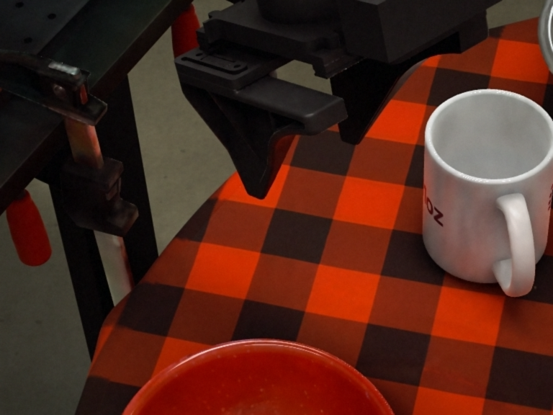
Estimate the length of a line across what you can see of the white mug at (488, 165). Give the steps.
Physical size ≈ 12.3 cm
Edges: (485, 283), (490, 89)
Size in the image = √((490 - 485)² + (283 - 89)²) = 194 px
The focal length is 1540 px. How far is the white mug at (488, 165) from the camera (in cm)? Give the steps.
Distance from the camera = focal length × physical size / size in the image = 1540 × 12.3 / 194 = 97.6 cm
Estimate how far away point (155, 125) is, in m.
2.158
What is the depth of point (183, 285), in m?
0.999
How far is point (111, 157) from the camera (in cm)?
113.8
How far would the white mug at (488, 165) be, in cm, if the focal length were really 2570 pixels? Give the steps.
Distance from the camera = focal length × physical size / size in the image = 2570 × 12.3 / 194 = 162.9 cm
